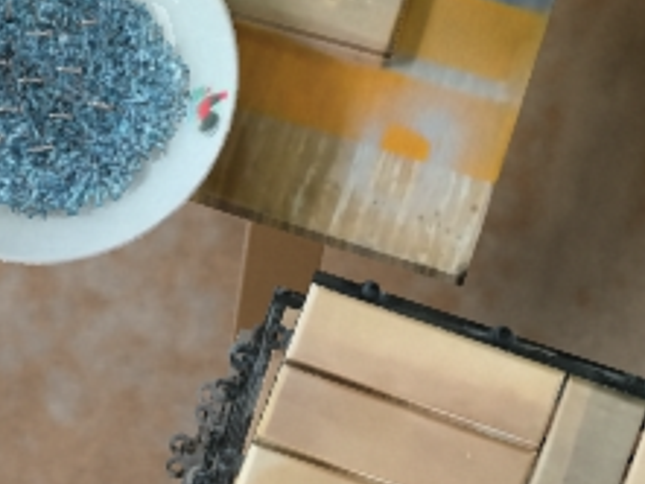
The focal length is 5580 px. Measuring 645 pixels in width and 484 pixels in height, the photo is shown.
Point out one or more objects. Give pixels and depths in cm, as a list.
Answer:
- wooden tile (404, 453): 304.3 cm

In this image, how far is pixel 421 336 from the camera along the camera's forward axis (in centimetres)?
306.4

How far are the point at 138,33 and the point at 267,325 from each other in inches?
7.21

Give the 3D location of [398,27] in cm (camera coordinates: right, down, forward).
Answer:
(4.3, -12.2, 316.5)

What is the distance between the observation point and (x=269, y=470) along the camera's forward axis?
119.47 inches

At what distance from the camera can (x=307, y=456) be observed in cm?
303.9

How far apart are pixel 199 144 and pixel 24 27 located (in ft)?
0.401

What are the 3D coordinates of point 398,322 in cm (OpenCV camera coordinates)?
(4.2, 4.4, 306.6)

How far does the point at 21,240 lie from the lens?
3.093 metres

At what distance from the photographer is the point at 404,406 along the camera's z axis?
305.1 cm

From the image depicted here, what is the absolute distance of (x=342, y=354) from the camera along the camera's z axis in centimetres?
305.8

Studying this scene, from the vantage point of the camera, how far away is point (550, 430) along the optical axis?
120.19 inches

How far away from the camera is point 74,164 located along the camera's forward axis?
3.116 metres

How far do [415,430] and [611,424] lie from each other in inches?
4.23

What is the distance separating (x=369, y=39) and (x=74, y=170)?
18.7cm
